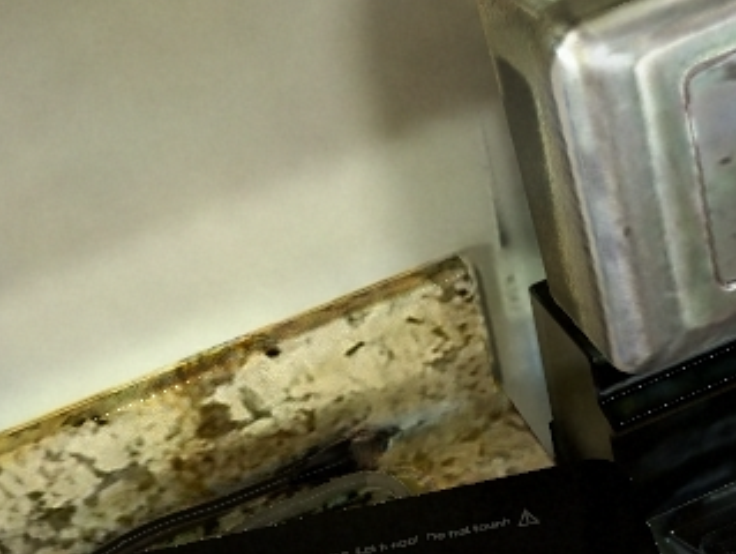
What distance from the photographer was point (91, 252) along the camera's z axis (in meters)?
0.524

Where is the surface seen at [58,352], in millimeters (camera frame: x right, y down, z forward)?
(-171, 41, 549)

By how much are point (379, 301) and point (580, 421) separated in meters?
0.126

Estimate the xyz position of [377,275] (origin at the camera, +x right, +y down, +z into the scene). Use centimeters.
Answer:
(0.5, -0.1, 59.3)

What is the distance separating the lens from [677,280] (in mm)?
438

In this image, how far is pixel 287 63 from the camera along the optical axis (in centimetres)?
50.5

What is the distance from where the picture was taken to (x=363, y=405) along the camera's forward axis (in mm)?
613

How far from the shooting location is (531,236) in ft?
2.020

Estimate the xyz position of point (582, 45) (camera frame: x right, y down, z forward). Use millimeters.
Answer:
(82, -89, 391)

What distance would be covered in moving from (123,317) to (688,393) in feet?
0.968

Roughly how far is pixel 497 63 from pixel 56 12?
0.203 meters

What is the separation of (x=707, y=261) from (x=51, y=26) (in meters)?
0.311

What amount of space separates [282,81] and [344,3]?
5.0 centimetres

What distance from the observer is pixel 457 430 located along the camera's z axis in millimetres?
627

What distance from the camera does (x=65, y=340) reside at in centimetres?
54.7

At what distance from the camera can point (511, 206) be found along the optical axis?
0.599 meters

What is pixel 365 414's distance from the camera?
0.618 metres

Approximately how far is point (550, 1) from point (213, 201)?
21.6cm
